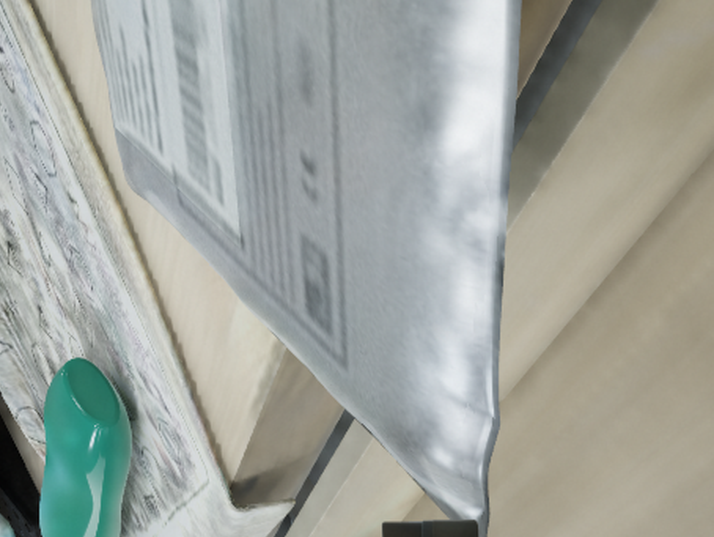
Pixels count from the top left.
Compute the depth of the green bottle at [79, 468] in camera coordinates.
about 45.9 cm
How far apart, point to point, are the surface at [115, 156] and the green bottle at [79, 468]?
about 14.3 cm
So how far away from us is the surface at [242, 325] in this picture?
about 32.7 cm
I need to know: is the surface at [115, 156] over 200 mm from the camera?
yes
